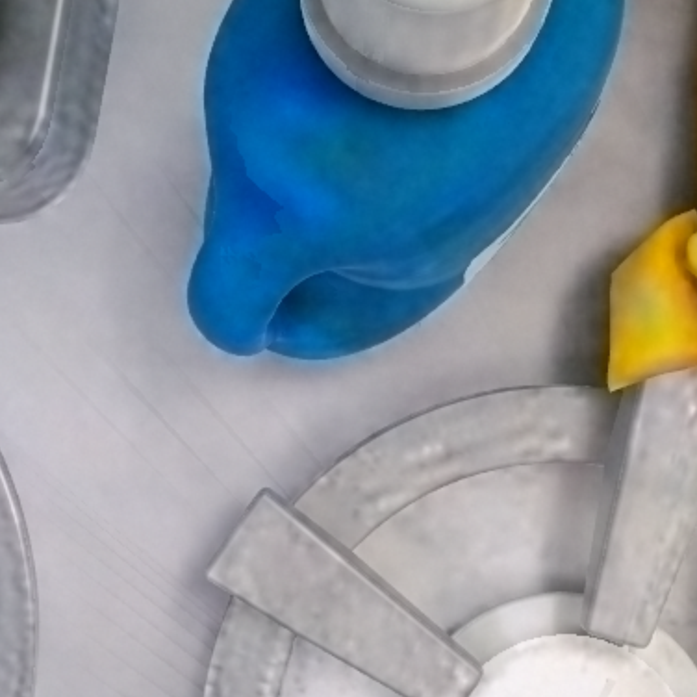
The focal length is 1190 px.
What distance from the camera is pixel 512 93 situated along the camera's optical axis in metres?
0.125

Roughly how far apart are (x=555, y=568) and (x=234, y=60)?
0.125m

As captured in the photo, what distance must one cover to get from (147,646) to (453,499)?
0.064m

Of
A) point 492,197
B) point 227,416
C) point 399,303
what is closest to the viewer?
point 492,197

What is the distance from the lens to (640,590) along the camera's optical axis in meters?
0.198

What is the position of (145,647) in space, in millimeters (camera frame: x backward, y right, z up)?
(-222, -38, -56)

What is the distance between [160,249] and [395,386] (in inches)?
2.02

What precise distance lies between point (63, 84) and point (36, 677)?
11.0 cm

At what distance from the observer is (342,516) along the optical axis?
21.2cm

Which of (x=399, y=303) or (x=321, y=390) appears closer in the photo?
(x=399, y=303)

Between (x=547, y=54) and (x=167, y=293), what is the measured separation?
0.114 metres

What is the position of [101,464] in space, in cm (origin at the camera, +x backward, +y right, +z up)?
(-22.3, -4.7, -2.2)

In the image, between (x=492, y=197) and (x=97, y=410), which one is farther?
(x=97, y=410)

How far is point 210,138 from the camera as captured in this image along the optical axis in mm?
135

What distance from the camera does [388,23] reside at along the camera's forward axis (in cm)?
10.4

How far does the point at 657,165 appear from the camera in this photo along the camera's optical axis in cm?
22.5

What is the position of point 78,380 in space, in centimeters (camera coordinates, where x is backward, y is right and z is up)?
(-22.4, -5.1, -0.6)

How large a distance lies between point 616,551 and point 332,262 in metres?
0.087

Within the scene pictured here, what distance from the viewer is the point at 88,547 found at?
22.2 centimetres

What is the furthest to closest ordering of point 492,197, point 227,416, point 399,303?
point 227,416 > point 399,303 > point 492,197

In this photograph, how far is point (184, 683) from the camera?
22.1 cm

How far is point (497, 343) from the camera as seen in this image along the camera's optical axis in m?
0.224

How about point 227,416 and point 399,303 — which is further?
point 227,416
